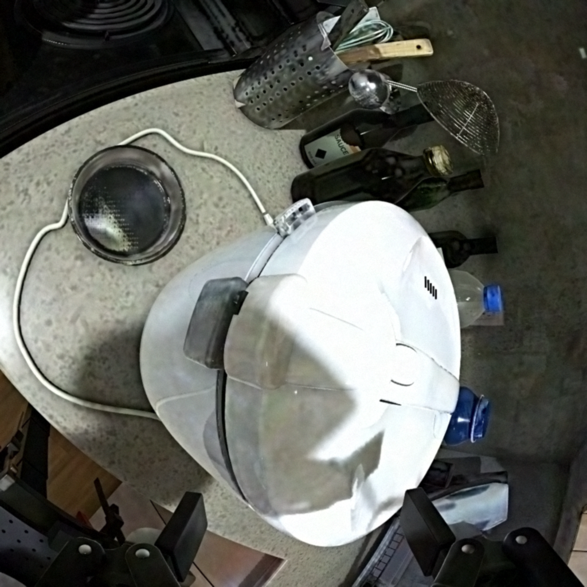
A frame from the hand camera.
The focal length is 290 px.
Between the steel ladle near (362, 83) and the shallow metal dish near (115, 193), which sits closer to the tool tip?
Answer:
the shallow metal dish
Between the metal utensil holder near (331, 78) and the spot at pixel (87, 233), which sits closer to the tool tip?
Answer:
the spot at pixel (87, 233)
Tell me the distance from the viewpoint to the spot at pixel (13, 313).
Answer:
18.9 cm
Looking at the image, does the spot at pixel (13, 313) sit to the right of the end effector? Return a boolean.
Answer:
false
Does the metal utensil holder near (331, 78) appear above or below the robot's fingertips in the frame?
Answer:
above
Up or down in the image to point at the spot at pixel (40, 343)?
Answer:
up
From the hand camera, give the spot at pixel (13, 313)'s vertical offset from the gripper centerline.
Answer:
up: 7.7 cm
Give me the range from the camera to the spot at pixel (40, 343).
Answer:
21.2 cm
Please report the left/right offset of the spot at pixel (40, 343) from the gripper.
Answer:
left: 25.7 cm
